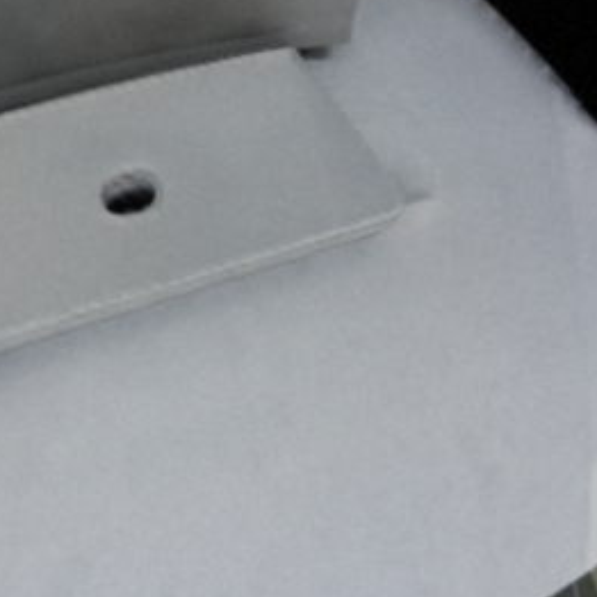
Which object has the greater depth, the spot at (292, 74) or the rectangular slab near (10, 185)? the spot at (292, 74)
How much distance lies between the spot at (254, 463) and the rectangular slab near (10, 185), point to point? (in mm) 125 mm
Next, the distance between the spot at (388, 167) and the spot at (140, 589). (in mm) 189 mm
